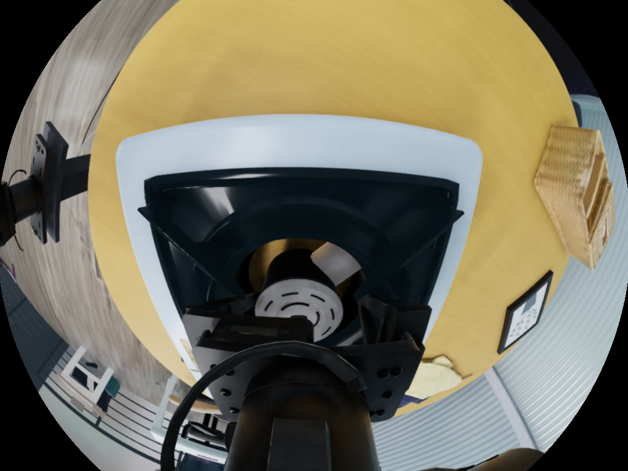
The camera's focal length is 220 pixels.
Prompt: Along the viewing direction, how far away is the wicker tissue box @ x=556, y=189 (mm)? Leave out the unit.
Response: 156

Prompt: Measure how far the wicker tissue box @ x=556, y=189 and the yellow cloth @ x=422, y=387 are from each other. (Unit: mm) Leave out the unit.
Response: 453

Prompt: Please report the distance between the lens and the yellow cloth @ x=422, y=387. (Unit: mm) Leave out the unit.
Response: 358

